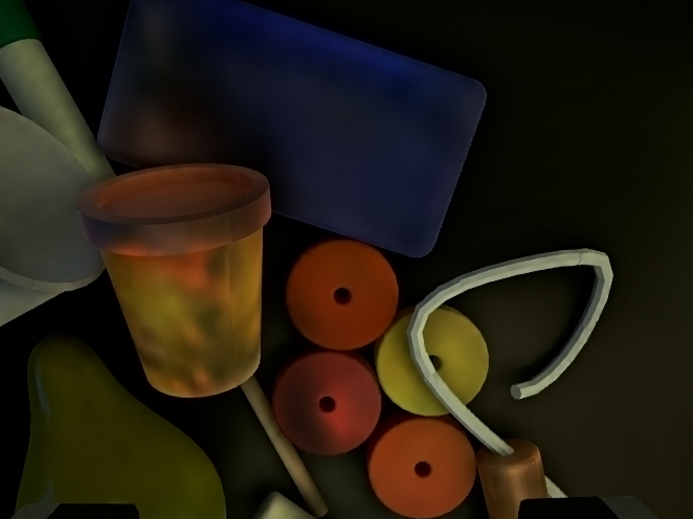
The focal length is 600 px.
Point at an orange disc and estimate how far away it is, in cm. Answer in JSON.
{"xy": [314, 306], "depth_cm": 18.9}
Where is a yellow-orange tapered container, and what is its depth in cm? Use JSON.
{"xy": [187, 267], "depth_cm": 14.3}
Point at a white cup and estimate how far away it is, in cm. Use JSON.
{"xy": [4, 180], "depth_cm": 17.9}
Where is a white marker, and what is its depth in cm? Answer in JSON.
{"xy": [283, 518], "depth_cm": 19.9}
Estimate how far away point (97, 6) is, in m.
0.186
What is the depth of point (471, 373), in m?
0.192
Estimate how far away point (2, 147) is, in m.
0.171
